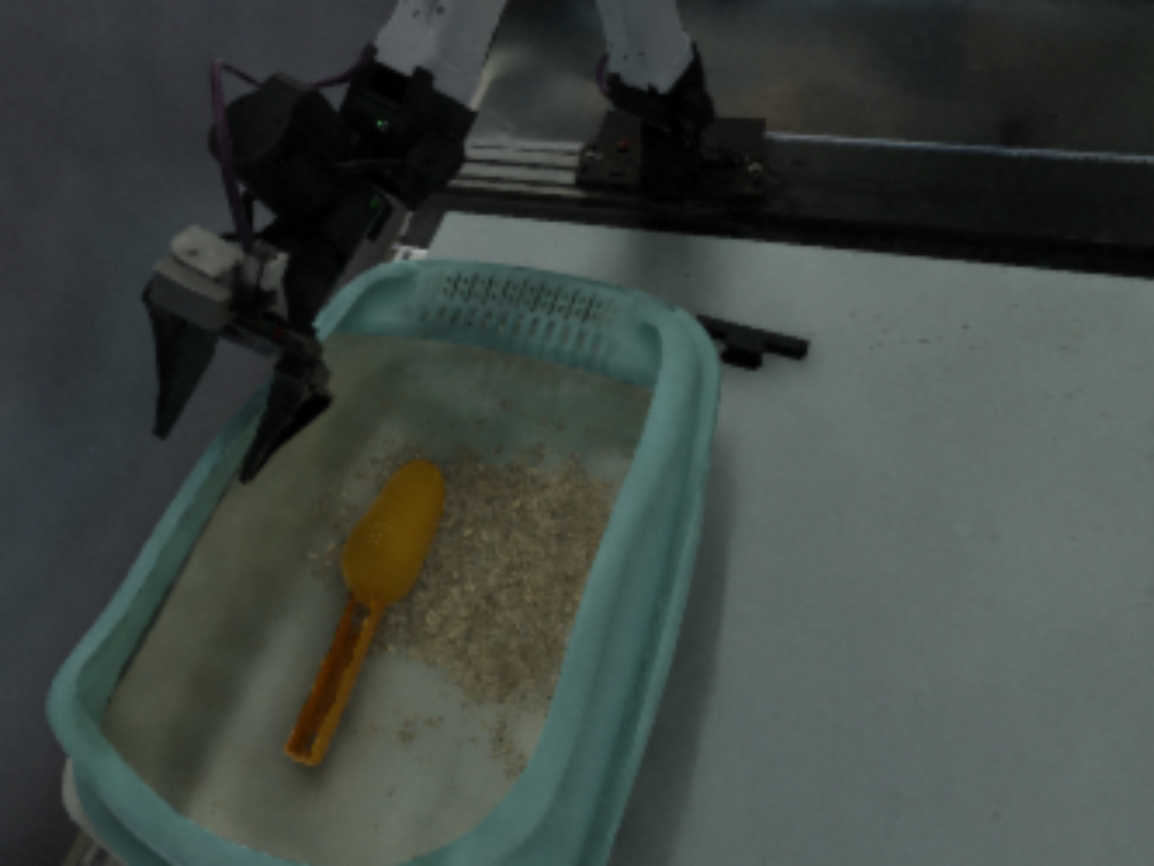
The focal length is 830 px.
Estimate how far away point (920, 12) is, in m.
1.05
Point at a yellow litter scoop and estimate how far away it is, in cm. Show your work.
Position in the image: (389, 569)
Edge pixels: (284, 754), (429, 464)
Size in pixels = sqrt((429 - 284)**2 + (754 - 464)**2) = 324 px
Real size ~ 22.6 cm
Distance = focal length * real size / size in pixels = 830 * 22.6 / 324 = 57.9 cm
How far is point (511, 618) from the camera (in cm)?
59.4
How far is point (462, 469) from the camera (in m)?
0.69
